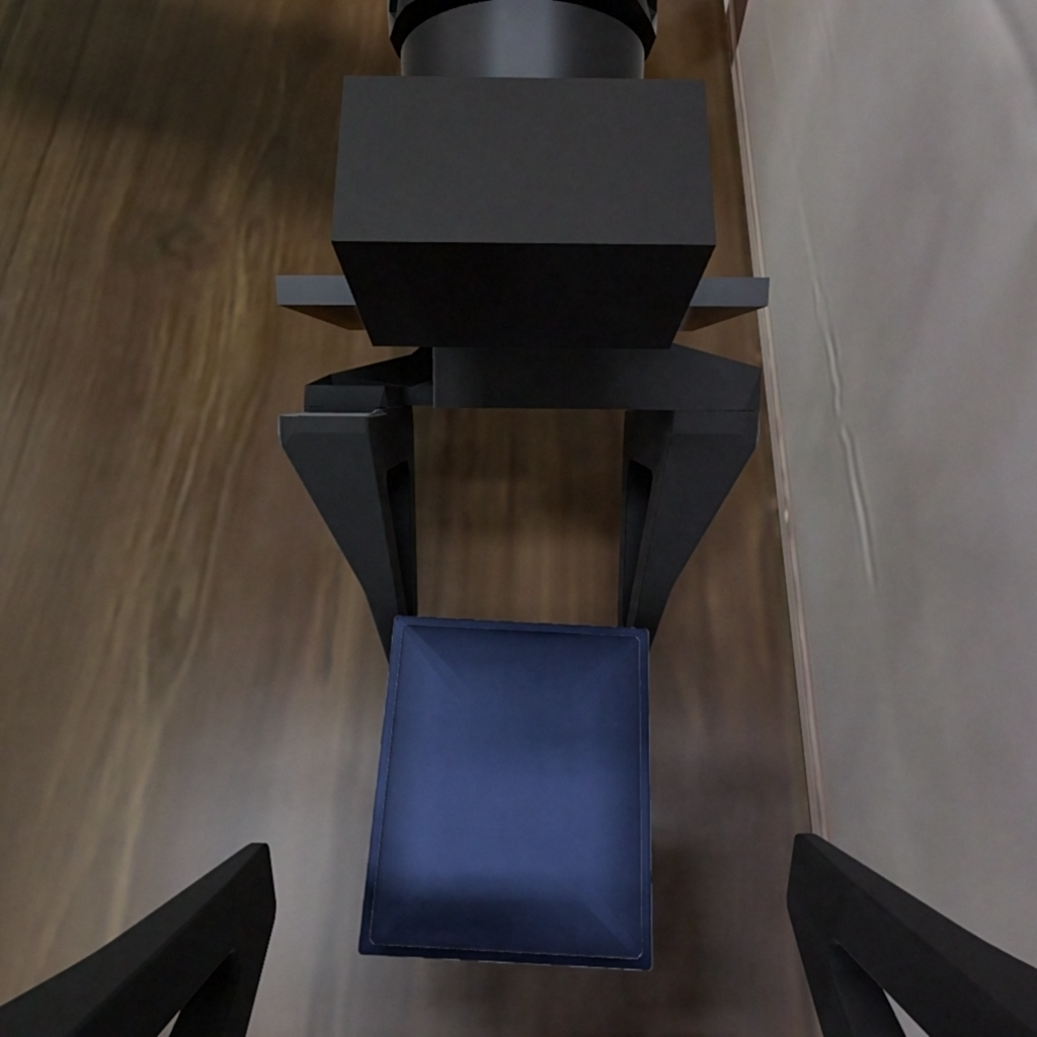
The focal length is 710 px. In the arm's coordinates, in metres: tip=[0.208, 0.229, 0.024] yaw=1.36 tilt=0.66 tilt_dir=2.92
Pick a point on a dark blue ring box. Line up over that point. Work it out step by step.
Dark blue ring box: pixel (471, 715)
Going straight down, the gripper lands at: (526, 855)
Gap right in the picture ≈ -0.011 m
Gap up in the picture ≈ 0.026 m
Picture right, in the arm's axes = (cos(yaw), sin(yaw)) = (cos(1.36), sin(1.36)) = (0.209, 0.978)
Picture up, in the arm's axes = (-sin(yaw), cos(yaw)) = (-0.978, 0.209)
Move = gap right × picture right + gap up × picture up = -0.011 × (0.209, 0.978) + 0.026 × (-0.978, 0.209) = (-0.028, -0.005) m
Target = tip + move = (0.208, 0.229) + (-0.028, -0.005) = (0.180, 0.224) m
Distance to move = √((-0.028)² + (-0.005)²) = 0.028 m
Already lined up (within 0.02 m)? 0.028 ≥ 0.02, so no
